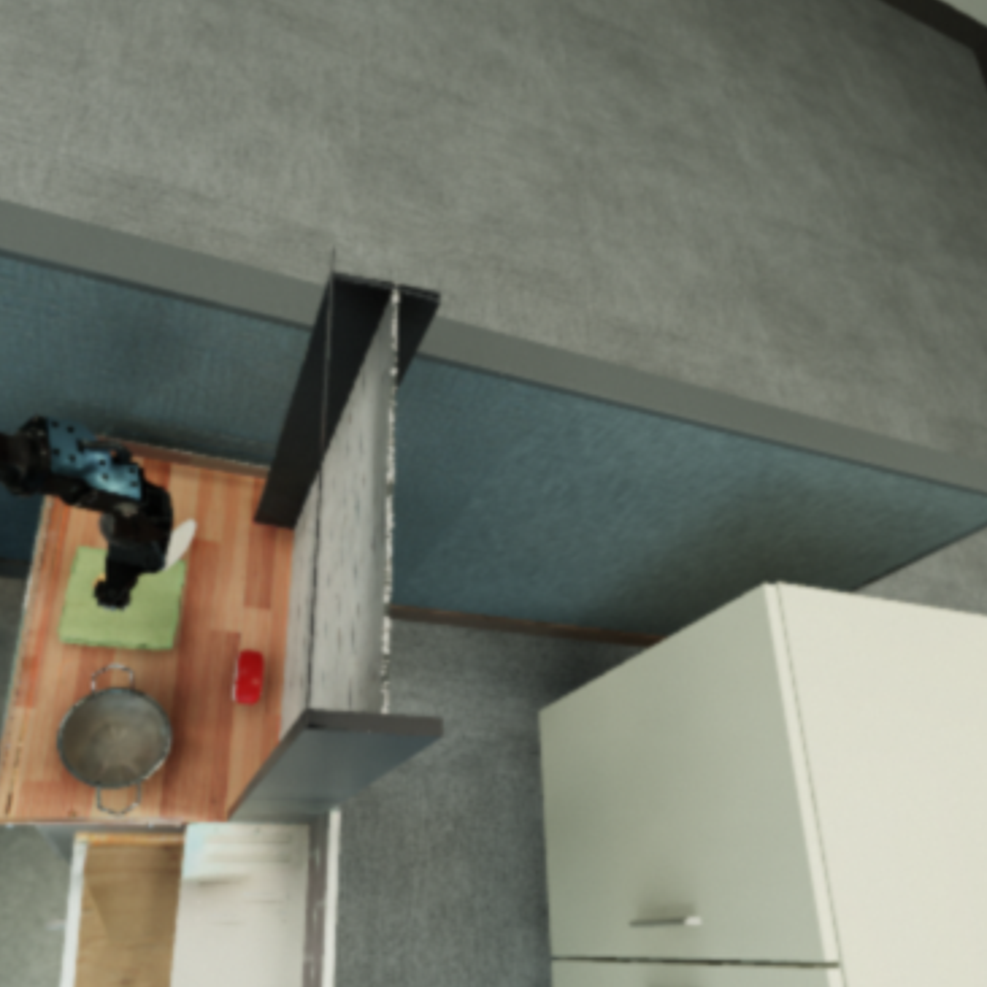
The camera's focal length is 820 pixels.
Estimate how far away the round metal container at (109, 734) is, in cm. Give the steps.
Physical span ~ 9.9 cm
Opposite edges: (81, 700), (148, 778)
Span in the image = sqrt((148 - 81)**2 + (778 - 700)**2) = 103 px
Distance = focal length * physical span / span in the image = 820 * 9.9 / 103 = 78.8 cm
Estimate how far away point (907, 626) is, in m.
1.093
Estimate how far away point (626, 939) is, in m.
1.208
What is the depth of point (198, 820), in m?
0.801
